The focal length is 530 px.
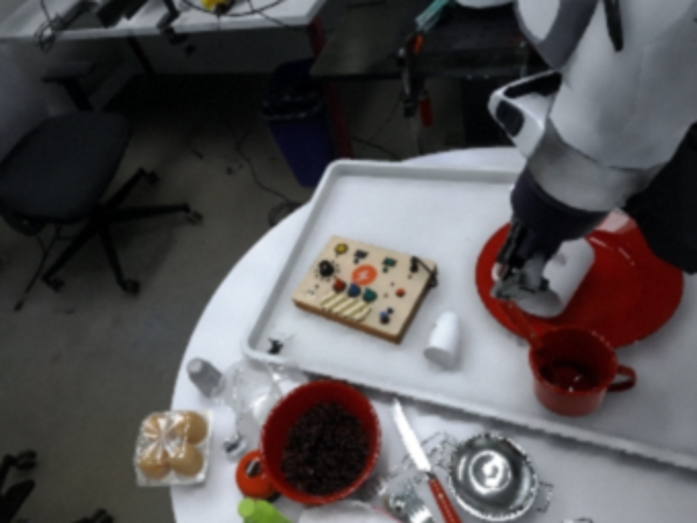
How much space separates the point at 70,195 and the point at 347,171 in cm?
123.2

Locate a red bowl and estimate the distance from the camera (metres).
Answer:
(288,417), 0.734 metres

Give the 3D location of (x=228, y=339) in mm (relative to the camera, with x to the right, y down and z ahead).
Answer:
(-207, 133, 884)

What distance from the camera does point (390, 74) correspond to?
3.286 feet

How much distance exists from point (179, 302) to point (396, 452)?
145.4 centimetres

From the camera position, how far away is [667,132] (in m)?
0.35

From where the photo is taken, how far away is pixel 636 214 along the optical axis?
1.410 ft

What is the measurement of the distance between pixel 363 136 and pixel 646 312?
1.74 m

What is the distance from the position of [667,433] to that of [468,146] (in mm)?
691

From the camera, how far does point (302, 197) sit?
217.4 centimetres

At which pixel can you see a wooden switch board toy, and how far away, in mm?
(329, 292), 850 mm

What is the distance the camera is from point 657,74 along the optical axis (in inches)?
12.67

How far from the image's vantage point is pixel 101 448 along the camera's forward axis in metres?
1.65

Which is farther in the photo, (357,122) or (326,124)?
(357,122)

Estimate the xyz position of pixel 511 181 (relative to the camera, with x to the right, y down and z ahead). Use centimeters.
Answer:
(27.4, -13.6, 94.8)

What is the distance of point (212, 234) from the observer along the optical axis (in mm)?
2165

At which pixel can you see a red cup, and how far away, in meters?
[595,359], 0.690 meters

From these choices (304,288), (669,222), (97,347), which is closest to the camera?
(669,222)

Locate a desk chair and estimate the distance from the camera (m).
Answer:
(46, 189), 1.835 m

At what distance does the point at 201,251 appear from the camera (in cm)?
211.8

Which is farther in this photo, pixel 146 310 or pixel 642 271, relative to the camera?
pixel 146 310
